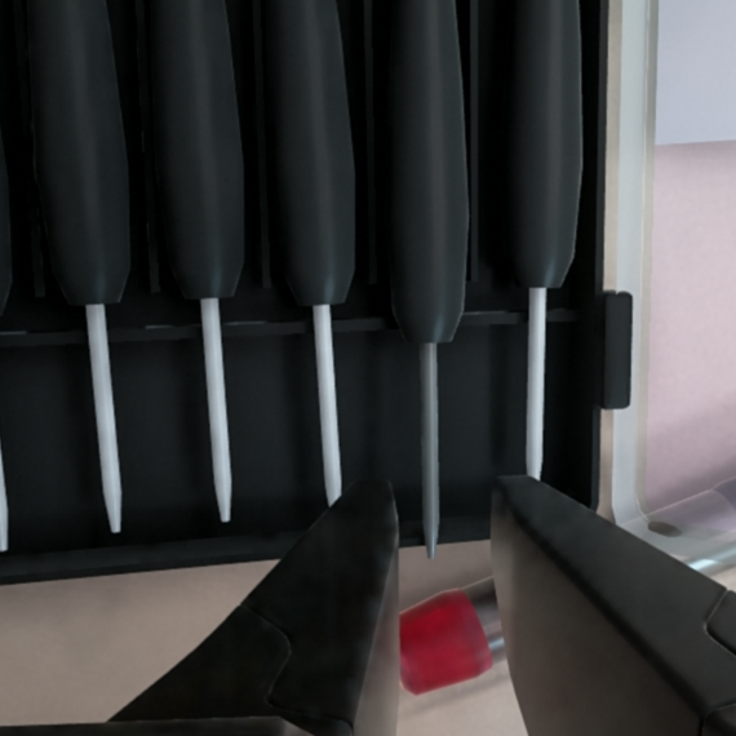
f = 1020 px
Query: I'd like to know the distance between the small black screwdriver at pixel (x=437, y=129) and the spot at pixel (x=403, y=372). Use millimeters.
Result: About 33 mm, straight-line.
Query: The spot at pixel (x=562, y=163) is how far from the camera, in millimeters?
Result: Its depth is about 132 mm.
Query: Determine the distance from the spot at pixel (x=74, y=341) to the spot at pixel (x=1, y=274). Use millimeters.
Result: Looks like 12 mm.
Query: Quick one: depth of the small black screwdriver at pixel (x=437, y=129), in millimeters?
Result: Looks like 126 mm.
Query: 70 mm — is the spot at pixel (x=156, y=293) closer than that to the camera?
Result: No
Query: Along the viewing direction, how far away is the spot at pixel (x=524, y=358), in millimeters?
Result: The depth is 145 mm.
Query: Depth check: which is nearer the camera, the spot at pixel (x=1, y=274) or the spot at pixel (x=575, y=385)?
Result: The spot at pixel (x=1, y=274) sits closer.
